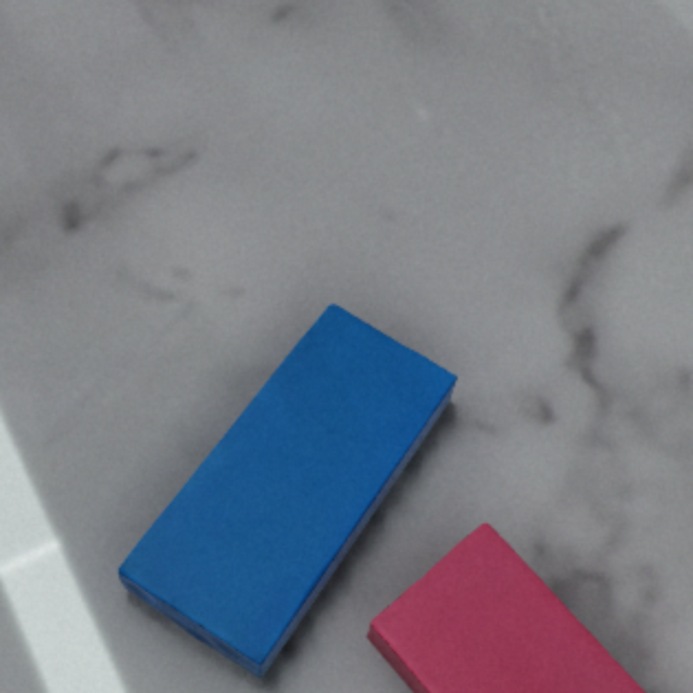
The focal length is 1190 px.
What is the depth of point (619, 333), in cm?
17.0
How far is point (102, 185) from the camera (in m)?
0.169
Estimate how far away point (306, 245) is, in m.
0.170
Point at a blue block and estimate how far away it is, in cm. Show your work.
Position in the image: (309, 480)
Endpoints: (185, 631), (386, 336)
Apparent span = √((386 − 185)² + (631 − 336)²) = 357 px
Physical span ≈ 4.3 cm
Distance from the camera = focal length × physical span ÷ apparent span = 1190 × 4.3 ÷ 357 = 14.3 cm
